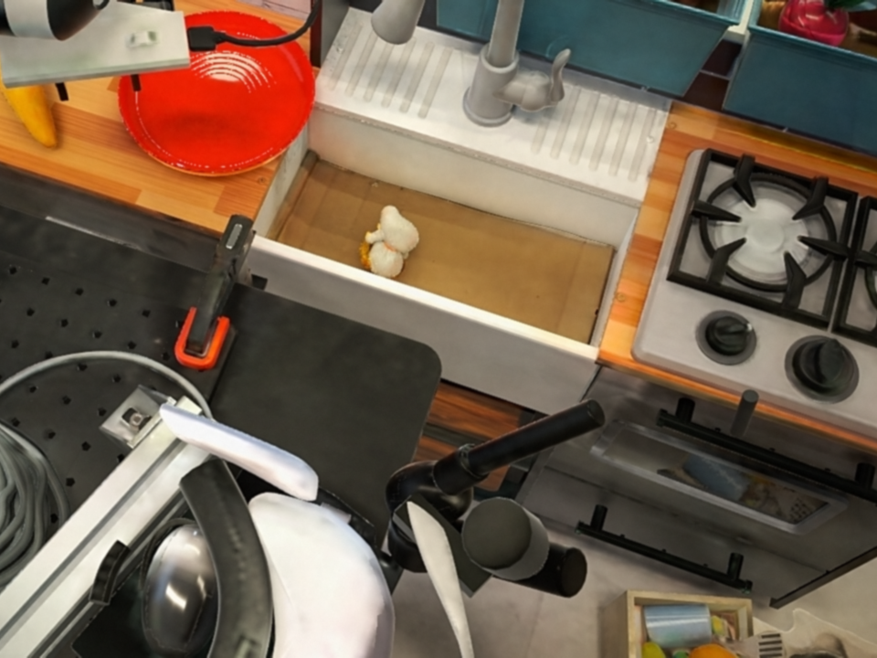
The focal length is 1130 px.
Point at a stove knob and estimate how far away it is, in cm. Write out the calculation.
Location: (808, 366)
Edge pixels: (822, 339), (822, 396)
Size in pixels = 396 − 339 = 57 px
Actual size ≈ 4.8 cm
Depth = focal length × actual size / size in pixels = 1130 × 4.8 / 57 = 95.2 cm
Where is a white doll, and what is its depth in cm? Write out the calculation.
Location: (396, 241)
Edge pixels: (371, 271), (407, 220)
Size in pixels = √((407 − 371)² + (271 − 220)²) = 62 px
Actual size ≈ 5.8 cm
Depth = focal length × actual size / size in pixels = 1130 × 5.8 / 62 = 105.7 cm
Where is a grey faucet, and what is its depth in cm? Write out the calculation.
Location: (397, 21)
Edge pixels: (370, 22), (417, 22)
Size in pixels = 417 − 370 = 47 px
Actual size ≈ 3.9 cm
Depth = focal length × actual size / size in pixels = 1130 × 3.9 / 47 = 93.8 cm
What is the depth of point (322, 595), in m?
0.600
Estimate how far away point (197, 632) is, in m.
0.634
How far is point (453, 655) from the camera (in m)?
1.396
